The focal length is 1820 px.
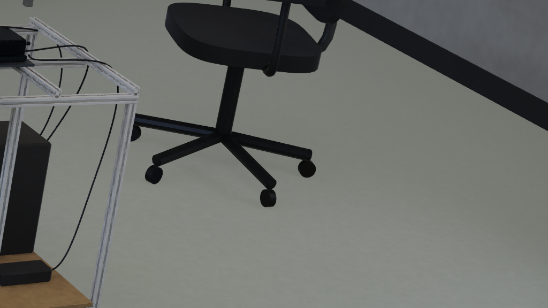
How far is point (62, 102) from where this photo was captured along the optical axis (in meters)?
4.097

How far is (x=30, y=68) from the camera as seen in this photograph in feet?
13.682

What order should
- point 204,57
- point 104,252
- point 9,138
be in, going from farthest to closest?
1. point 204,57
2. point 104,252
3. point 9,138

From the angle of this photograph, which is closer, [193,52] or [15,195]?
[15,195]

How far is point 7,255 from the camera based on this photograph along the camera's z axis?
4.529 meters

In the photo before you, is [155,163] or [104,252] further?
[155,163]

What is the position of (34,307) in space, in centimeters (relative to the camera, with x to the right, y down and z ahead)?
(-56.4, 36.2, 428.0)

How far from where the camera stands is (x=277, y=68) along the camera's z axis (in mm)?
5585

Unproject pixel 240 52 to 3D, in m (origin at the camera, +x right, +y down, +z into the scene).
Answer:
(-0.103, -0.309, 5.532)

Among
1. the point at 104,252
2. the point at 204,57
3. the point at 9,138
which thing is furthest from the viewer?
the point at 204,57

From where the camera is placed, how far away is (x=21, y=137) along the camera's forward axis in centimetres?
446.2

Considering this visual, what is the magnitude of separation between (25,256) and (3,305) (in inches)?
11.86

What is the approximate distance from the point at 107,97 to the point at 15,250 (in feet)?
1.926

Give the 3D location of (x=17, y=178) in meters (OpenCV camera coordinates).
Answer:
(-0.628, 0.061, 4.449)

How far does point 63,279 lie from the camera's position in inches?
175.68

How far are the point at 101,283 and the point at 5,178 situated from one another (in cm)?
42.7

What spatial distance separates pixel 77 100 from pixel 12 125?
16.9cm

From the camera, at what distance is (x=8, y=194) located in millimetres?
4101

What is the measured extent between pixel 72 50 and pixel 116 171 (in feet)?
1.139

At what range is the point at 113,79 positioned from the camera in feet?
13.968

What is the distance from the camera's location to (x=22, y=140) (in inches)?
174.91

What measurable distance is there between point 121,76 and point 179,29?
140.1 centimetres

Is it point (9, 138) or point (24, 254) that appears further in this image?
point (24, 254)
